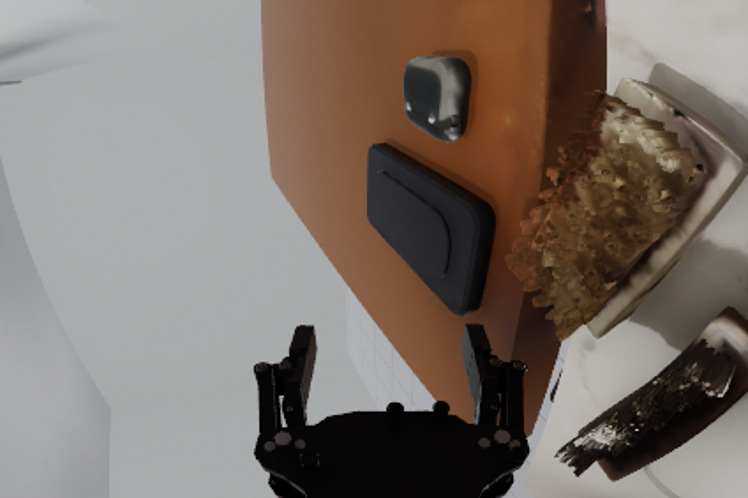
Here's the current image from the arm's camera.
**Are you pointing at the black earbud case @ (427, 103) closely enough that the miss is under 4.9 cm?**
No

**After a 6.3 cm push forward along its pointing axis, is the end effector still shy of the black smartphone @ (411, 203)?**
Yes

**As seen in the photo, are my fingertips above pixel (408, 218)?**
No

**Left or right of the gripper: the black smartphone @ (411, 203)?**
right

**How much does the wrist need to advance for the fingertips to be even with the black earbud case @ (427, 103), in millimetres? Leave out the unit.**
107

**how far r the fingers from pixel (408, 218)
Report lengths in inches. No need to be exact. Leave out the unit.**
5

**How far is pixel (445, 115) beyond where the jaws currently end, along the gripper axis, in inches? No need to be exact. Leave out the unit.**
4

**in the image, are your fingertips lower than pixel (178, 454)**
No

